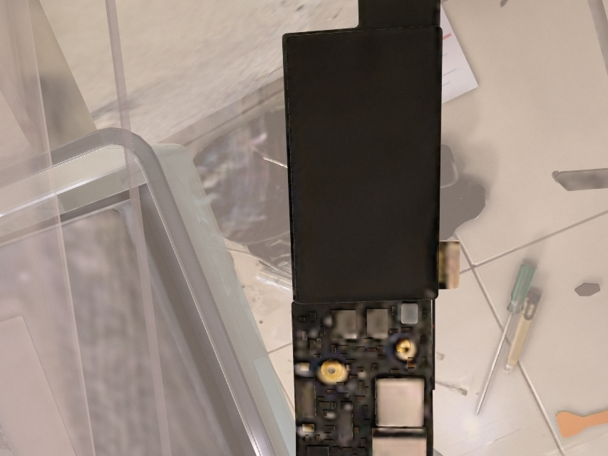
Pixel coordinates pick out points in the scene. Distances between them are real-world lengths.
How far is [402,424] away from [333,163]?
75 millimetres

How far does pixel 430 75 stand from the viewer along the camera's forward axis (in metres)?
0.16

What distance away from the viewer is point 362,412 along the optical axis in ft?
0.61

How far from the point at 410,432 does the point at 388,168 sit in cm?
7.5

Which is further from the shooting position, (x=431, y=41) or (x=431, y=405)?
(x=431, y=405)

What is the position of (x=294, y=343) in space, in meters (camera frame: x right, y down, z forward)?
(-0.003, 0.032, 0.182)

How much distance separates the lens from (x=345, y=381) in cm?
18.3

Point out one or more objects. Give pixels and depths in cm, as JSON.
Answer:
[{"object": "opened laptop chassis", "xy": [379, 101], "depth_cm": 16.3}]

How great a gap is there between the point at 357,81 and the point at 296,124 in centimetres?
1.8

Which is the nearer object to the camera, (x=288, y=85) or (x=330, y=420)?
(x=288, y=85)

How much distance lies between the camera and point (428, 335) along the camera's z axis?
0.584 ft

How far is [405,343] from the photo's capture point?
179mm

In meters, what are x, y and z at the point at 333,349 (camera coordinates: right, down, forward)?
(0.008, 0.033, 0.181)

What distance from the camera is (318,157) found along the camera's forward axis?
0.548 feet

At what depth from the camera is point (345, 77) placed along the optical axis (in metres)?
0.16

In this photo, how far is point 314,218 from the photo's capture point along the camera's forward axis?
0.17 meters
